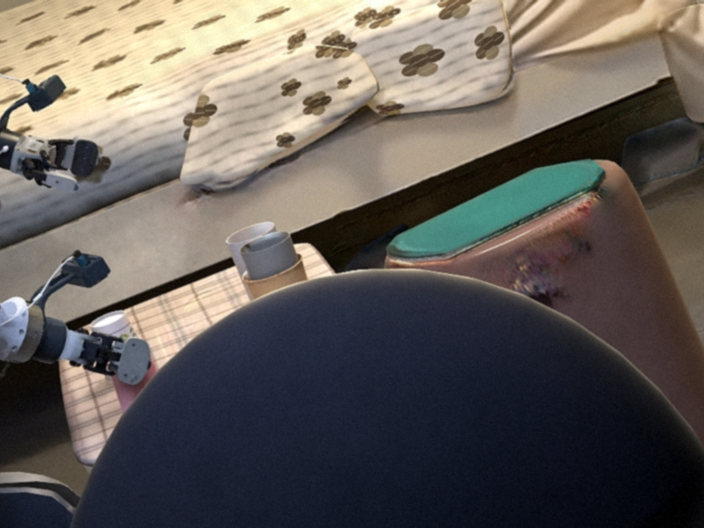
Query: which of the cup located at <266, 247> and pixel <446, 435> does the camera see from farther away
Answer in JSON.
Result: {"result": "cup located at <266, 247>"}
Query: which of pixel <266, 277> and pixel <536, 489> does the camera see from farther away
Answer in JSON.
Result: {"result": "pixel <266, 277>"}
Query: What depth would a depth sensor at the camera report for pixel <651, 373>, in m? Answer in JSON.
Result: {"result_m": 3.74}
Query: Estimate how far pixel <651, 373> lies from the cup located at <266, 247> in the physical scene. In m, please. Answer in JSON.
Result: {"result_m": 0.67}
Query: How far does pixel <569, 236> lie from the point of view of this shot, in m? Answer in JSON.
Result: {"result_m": 3.66}
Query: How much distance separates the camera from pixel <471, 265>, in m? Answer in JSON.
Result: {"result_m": 3.61}
